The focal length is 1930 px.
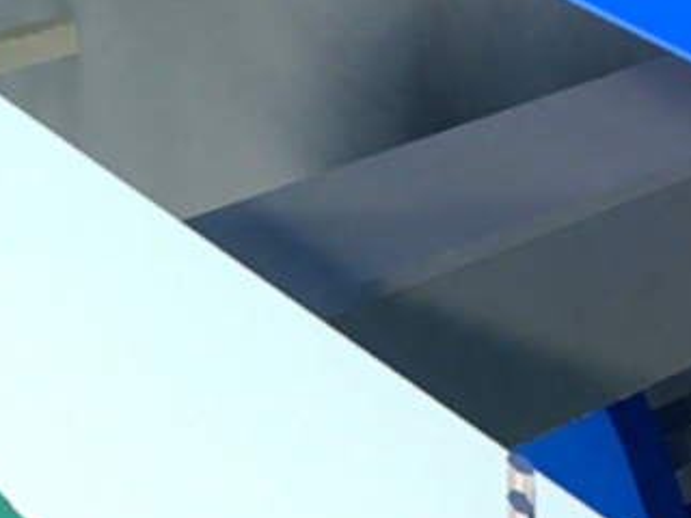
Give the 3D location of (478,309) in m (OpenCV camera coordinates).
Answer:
(0.019, 0.007, 0.271)

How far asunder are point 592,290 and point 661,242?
14 millimetres

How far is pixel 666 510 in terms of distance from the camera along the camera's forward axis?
76.1 cm

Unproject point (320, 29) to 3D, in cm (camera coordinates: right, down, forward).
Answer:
(-2.3, -21.6, 182.1)

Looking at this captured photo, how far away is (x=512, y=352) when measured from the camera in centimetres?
27.8

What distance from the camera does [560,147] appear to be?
0.293 meters

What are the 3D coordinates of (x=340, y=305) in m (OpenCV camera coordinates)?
(-0.001, 0.006, 0.257)

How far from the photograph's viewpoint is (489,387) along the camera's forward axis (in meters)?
0.277

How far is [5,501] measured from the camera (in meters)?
0.179

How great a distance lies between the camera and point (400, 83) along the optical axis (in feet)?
5.672

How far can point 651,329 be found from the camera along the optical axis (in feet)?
0.959

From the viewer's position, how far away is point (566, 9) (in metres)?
1.482

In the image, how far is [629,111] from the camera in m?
0.303
